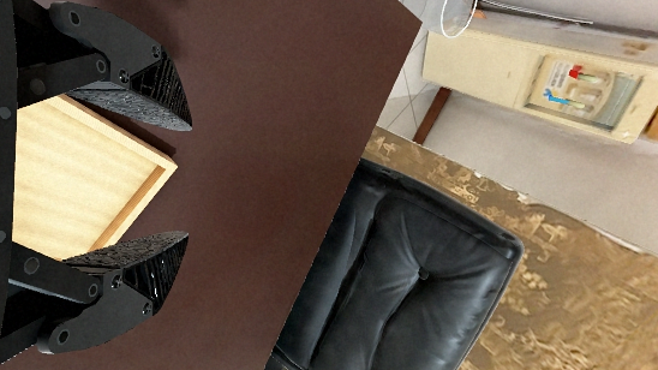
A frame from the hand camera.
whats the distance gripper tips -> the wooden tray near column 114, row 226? 7.6 inches
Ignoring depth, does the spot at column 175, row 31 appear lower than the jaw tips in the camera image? no
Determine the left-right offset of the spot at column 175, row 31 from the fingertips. 2.4 inches to the left
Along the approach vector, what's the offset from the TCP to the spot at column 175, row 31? 4.1 inches
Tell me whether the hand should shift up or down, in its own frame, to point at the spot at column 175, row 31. up
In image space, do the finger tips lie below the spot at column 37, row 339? no
